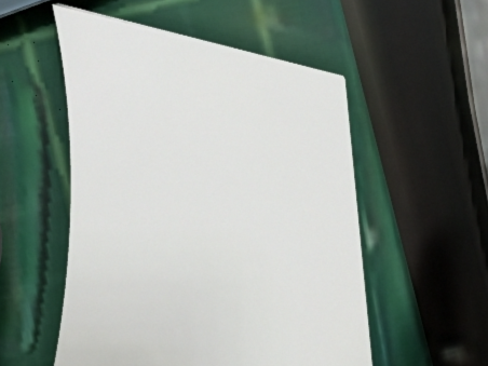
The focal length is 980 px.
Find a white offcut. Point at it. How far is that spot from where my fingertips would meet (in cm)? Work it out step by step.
Where the fingertips would meet: pixel (248, 191), depth ≈ 10.4 cm
White offcut: pixel (229, 283), depth ≈ 11.9 cm
Forward = object depth - fingertip depth = 11.9 - 10.4 = 1.5 cm
Right of the fingertips ≈ -0.3 cm
Down from the fingertips ≈ 1.3 cm
Total distance = √(forward² + right² + down²) = √(1.5² + (-0.3)² + 1.3²) = 2.0 cm
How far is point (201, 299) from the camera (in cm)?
11.9
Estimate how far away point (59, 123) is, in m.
0.121
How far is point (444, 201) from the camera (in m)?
0.126
